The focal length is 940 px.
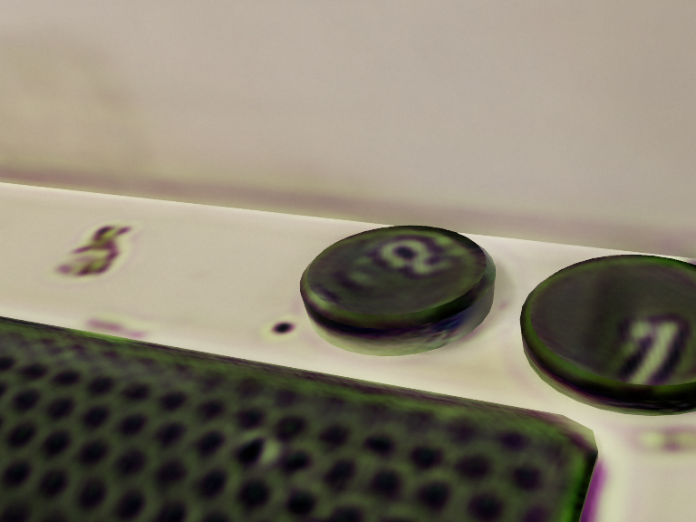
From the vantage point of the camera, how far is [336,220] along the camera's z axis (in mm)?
188

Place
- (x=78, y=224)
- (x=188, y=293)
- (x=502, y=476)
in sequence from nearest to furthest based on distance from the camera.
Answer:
(x=502, y=476)
(x=188, y=293)
(x=78, y=224)

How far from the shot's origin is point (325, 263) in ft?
0.529

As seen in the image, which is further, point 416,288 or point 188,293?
point 188,293

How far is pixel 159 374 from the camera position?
0.489ft

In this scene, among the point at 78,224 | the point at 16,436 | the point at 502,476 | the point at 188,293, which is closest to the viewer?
the point at 502,476

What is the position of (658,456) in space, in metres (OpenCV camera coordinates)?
(0.040, 0.025, 0.121)

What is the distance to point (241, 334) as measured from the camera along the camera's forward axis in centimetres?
15.8

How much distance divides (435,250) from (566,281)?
2.4 centimetres

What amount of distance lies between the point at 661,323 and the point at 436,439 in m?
0.038

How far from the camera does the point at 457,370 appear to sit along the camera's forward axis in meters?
0.142

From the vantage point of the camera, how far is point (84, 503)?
13.4 centimetres

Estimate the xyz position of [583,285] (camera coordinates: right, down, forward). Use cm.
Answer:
(3.7, 0.4, 14.8)

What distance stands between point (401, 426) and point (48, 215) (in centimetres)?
11.1

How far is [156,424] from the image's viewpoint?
140 mm

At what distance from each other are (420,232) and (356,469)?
2.12 inches

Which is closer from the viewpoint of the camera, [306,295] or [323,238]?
[306,295]

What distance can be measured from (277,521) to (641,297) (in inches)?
2.53

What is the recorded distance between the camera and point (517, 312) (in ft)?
0.502

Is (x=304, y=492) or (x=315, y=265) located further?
(x=315, y=265)

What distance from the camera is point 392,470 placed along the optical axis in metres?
0.125

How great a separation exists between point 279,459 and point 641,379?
2.00 inches

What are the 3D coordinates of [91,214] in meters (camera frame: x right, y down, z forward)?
(-0.055, -0.010, 0.205)
